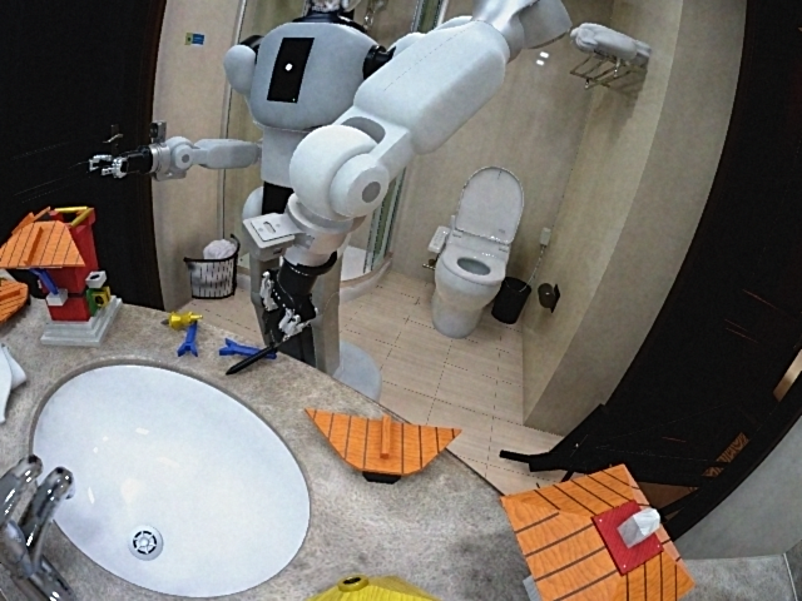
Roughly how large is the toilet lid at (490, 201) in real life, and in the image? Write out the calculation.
Real size: about 38.5 cm
Opposite edges: (461, 192), (521, 211)
Apparent size = sqrt((521 - 461)^2 + (211 - 192)^2) = 63 px
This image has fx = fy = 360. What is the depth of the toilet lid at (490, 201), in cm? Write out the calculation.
Depth = focal length * real size / apparent size = 360 * 38.5 / 63 = 220.0 cm
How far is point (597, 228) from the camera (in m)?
1.399
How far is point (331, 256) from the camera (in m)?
0.421
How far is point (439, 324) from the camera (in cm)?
219.0
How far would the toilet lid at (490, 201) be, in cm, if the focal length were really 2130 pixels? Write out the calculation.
Depth = focal length * real size / apparent size = 2130 * 38.5 / 63 = 1301.7 cm
